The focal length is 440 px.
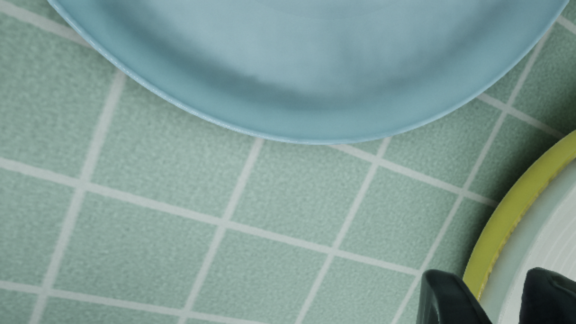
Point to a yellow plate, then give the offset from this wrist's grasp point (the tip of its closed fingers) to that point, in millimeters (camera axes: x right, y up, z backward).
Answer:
[532, 190], offset (45, 25, -58)

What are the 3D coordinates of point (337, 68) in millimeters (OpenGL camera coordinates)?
(16, 30, -144)

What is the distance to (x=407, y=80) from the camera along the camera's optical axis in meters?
0.152

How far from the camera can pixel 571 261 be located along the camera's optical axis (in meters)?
0.204

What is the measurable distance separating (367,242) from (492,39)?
0.088 metres

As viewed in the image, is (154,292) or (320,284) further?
(320,284)

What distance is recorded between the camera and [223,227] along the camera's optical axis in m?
0.154

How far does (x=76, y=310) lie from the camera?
0.480ft

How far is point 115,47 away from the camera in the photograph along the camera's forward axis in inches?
4.24

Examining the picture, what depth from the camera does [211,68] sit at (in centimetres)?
13.0

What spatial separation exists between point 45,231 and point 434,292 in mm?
113

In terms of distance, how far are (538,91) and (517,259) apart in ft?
0.229

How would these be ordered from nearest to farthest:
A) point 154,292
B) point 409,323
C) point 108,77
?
point 108,77
point 154,292
point 409,323

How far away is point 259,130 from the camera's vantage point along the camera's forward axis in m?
0.123

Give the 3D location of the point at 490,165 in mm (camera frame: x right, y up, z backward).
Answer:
(85, -1, -186)

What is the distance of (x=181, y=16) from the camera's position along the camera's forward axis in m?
0.124

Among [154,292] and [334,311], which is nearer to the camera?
[154,292]

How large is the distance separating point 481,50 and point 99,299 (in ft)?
0.507
